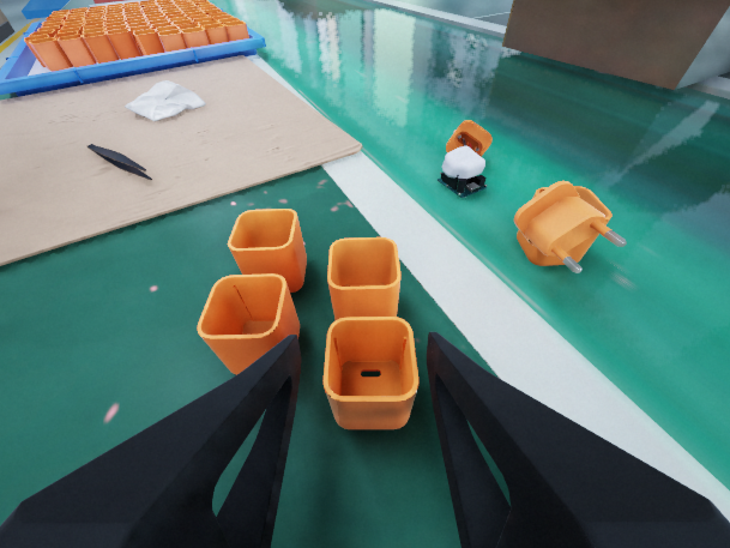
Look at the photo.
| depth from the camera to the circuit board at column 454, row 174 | 23 centimeters |
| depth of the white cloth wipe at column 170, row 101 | 34 centimeters |
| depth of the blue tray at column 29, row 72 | 46 centimeters |
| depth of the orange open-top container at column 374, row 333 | 12 centimeters |
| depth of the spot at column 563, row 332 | 16 centimeters |
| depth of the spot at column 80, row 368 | 14 centimeters |
